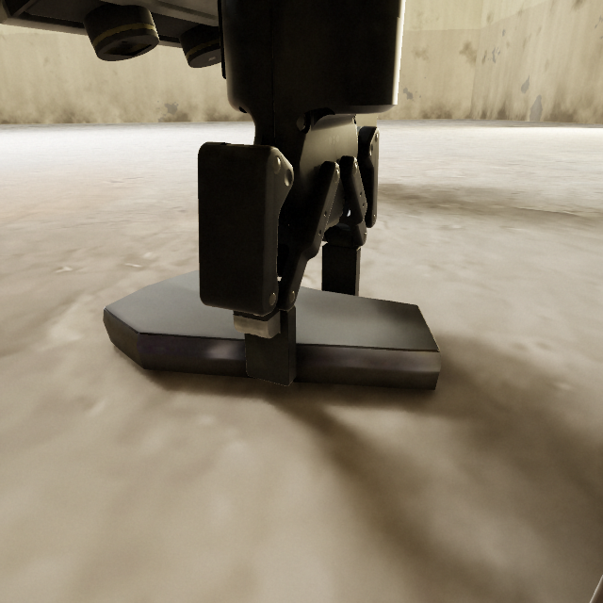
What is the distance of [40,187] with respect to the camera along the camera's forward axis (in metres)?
0.81

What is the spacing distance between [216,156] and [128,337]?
0.12 metres

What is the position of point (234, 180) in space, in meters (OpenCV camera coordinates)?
(-0.022, -0.040, 0.150)

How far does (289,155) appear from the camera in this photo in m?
0.17

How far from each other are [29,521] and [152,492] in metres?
0.04

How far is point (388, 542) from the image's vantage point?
0.450ft

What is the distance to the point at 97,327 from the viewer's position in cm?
27.8

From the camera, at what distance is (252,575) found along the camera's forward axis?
0.420 ft

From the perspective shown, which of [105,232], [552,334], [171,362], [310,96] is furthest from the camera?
[105,232]

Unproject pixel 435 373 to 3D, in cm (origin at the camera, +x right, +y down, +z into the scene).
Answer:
(6.1, 3.3, 20.6)

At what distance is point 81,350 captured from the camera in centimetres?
25.1

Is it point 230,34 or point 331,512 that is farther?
point 230,34

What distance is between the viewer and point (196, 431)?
186 millimetres

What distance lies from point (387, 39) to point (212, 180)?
0.283 feet

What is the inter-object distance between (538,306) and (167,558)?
268 millimetres

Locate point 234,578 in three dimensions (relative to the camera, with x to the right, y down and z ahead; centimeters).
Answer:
(-1.9, 7.8, 12.7)

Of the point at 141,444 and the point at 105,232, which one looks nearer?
the point at 141,444

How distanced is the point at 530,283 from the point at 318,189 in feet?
0.74

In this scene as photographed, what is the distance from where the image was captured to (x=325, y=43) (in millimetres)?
160

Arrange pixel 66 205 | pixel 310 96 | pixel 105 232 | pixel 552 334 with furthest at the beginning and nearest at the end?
pixel 66 205 > pixel 105 232 > pixel 552 334 > pixel 310 96

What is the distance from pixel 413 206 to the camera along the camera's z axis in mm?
614

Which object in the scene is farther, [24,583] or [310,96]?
[310,96]

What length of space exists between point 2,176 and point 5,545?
3.432 feet
